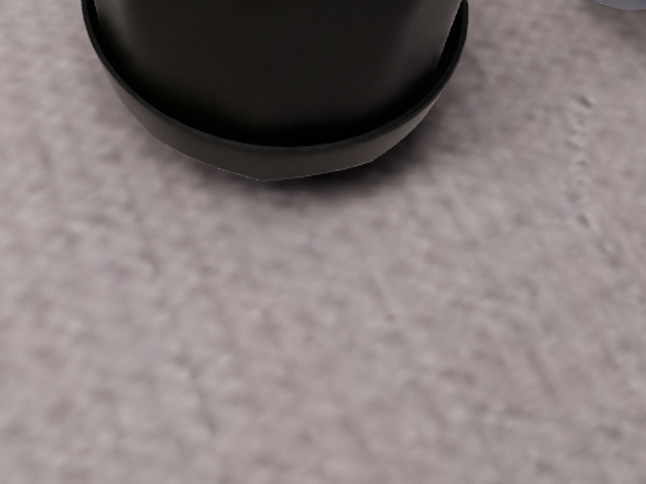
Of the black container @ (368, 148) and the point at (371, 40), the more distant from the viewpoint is the black container @ (368, 148).
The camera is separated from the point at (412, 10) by 0.10 m.
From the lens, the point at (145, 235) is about 0.13 m away.
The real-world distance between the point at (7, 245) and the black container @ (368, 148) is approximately 0.07 m.
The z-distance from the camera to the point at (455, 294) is 0.13 m.
